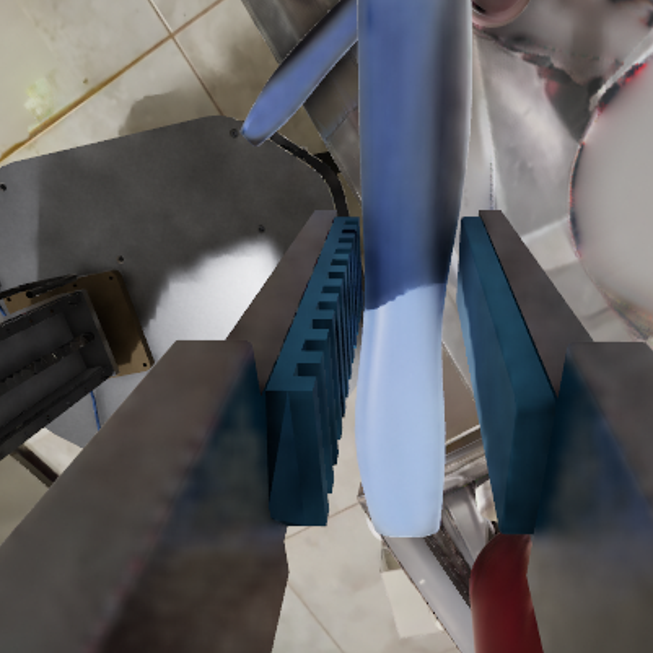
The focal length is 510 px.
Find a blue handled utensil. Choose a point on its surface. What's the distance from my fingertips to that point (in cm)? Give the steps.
Where the fingertips would meet: pixel (407, 259), depth ≈ 8.7 cm
Blue handled utensil: pixel (403, 277), depth ≈ 8.3 cm
Forward = object depth - fingertip depth = 8.3 - 8.7 = -0.4 cm
Right of the fingertips ≈ -0.1 cm
Down from the fingertips ≈ 0.3 cm
Straight-line distance = √(forward² + right² + down²) = √((-0.4)² + (-0.1)² + 0.3²) = 0.5 cm
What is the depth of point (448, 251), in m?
0.082
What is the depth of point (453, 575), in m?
0.463
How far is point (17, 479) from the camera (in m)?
1.297
